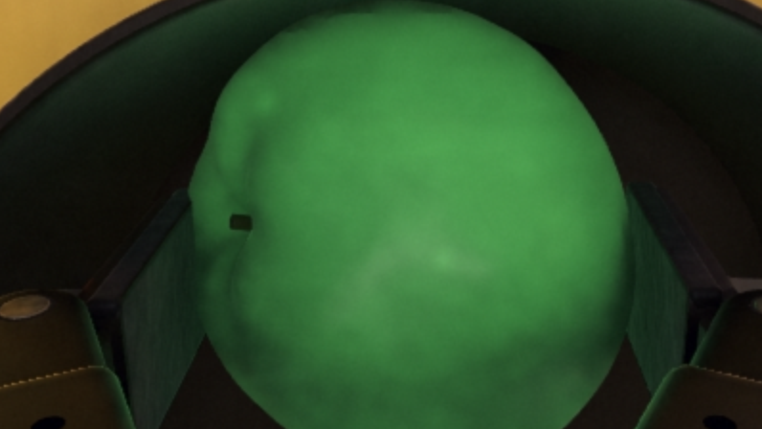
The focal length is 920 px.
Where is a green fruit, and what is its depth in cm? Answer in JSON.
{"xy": [355, 292], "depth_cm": 10.7}
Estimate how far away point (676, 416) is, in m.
0.07
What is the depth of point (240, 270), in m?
0.12
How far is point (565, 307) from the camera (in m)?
0.11
